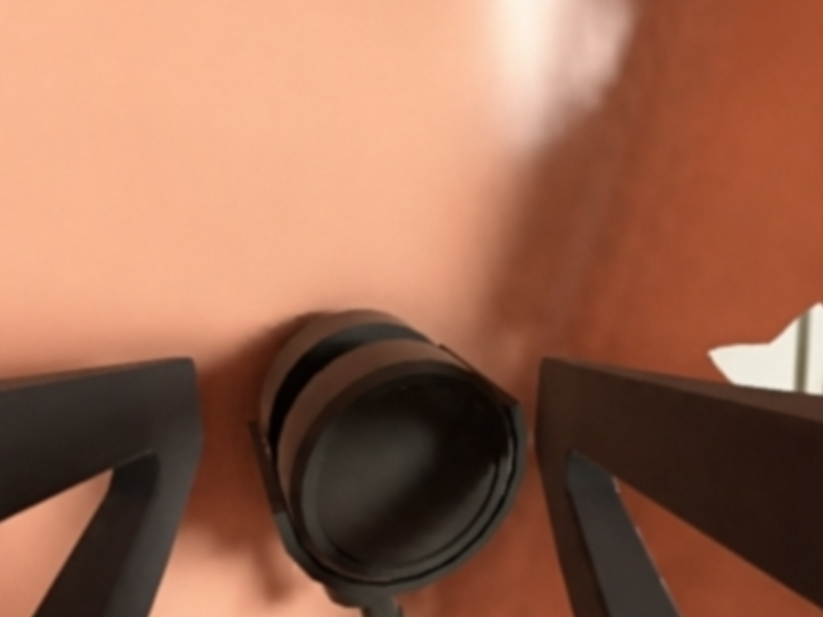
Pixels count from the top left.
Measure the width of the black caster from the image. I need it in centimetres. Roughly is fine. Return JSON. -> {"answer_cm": 4}
